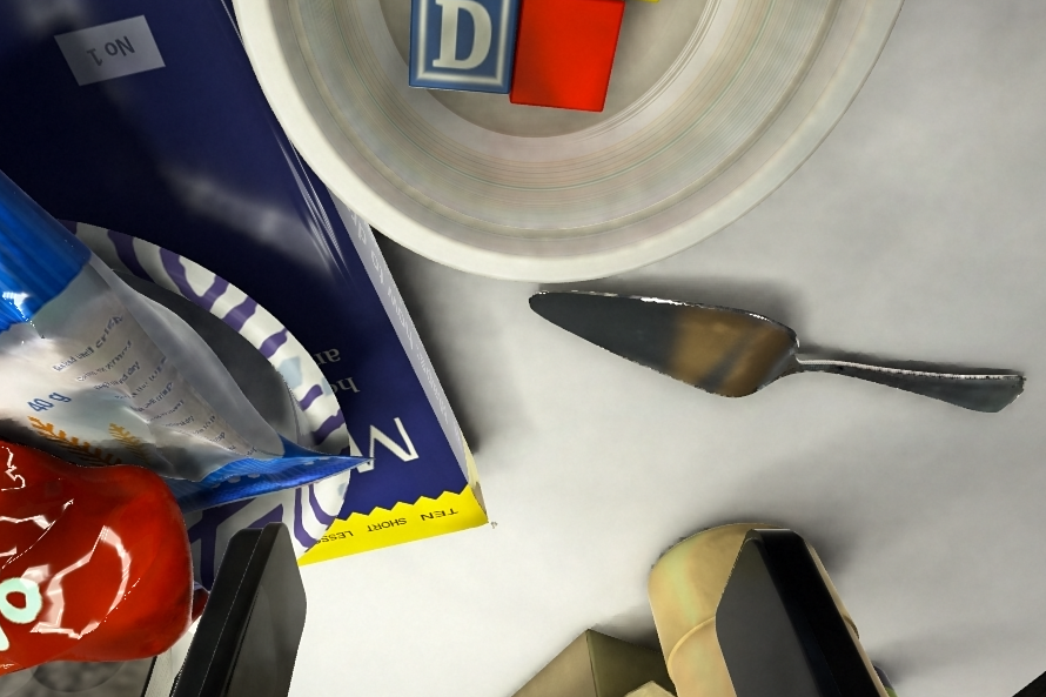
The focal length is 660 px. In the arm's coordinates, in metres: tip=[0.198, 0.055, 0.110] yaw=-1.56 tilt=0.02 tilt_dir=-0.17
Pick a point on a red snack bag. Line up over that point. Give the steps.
Red snack bag: pixel (96, 547)
Spot straight below the gripper: (486, 222)
Offset right in the picture ≈ -0.104 m
Offset up in the picture ≈ -0.060 m
Picture right, in the arm's axes = (cos(yaw), sin(yaw)) = (cos(-1.56), sin(-1.56)) = (0.011, -1.000)
Picture up, in the arm's axes = (-sin(yaw), cos(yaw)) = (1.000, 0.011)
Move = offset right × picture right + offset up × picture up = -0.104 × (0.011, -1.000) + (-0.060) × (1.000, 0.011) = (-0.061, 0.103) m
Goal = tip + move = (0.198, 0.055) + (-0.061, 0.103) = (0.137, 0.158) m
Length of the move = √((-0.061)² + 0.103²) = 0.120 m
Lined up already (within 0.02 m)? 0.120 ≥ 0.02, so no
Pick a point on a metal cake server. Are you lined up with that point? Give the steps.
Metal cake server: pixel (704, 334)
Spot straight below the gripper: (486, 222)
Offset right in the picture ≈ 0.089 m
Offset up in the picture ≈ -0.066 m
Picture right, in the arm's axes = (cos(yaw), sin(yaw)) = (cos(-1.56), sin(-1.56)) = (0.011, -1.000)
Picture up, in the arm's axes = (-sin(yaw), cos(yaw)) = (1.000, 0.011)
Move = offset right × picture right + offset up × picture up = 0.089 × (0.011, -1.000) + (-0.066) × (1.000, 0.011) = (-0.065, -0.090) m
Goal = tip + move = (0.198, 0.055) + (-0.065, -0.090) = (0.133, -0.035) m
Length of the move = √((-0.065)² + (-0.090)²) = 0.111 m
Lined up (within 0.02 m)? 0.111 ≥ 0.02, so no
